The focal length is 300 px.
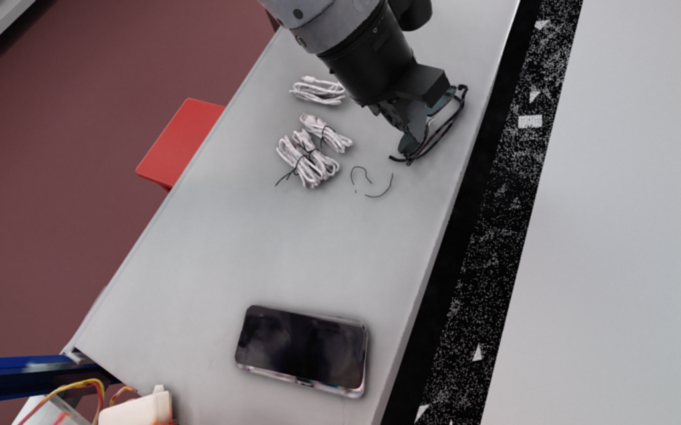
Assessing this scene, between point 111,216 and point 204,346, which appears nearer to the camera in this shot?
point 204,346

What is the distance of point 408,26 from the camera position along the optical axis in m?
0.26

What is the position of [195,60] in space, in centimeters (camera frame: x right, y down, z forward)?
(-86.7, -91.0, 178.9)

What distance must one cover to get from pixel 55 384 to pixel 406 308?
1.497 ft

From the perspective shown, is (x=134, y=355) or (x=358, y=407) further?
(x=134, y=355)

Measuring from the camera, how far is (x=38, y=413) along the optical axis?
0.36m

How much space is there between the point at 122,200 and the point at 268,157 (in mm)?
1399

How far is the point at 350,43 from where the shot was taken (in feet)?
0.72

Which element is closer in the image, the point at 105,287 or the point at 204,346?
the point at 204,346

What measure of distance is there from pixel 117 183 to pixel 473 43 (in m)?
1.71

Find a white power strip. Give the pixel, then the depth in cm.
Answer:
(122, 414), 31.2 cm

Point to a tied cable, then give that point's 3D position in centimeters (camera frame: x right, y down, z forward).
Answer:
[304,138], at (-5.2, -10.7, 43.2)

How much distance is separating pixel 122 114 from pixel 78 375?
69.90 inches

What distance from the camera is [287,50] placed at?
0.54m

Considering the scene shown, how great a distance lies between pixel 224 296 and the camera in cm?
37.7

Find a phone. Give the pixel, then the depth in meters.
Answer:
[326, 339], 0.323 meters

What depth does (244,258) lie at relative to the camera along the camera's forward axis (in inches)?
15.45

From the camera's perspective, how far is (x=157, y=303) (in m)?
0.39

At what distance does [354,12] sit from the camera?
20.2cm

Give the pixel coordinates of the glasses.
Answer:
[409, 149]

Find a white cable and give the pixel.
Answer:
(312, 90)

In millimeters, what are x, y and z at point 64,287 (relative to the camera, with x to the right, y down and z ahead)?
(-1230, 336, 1330)
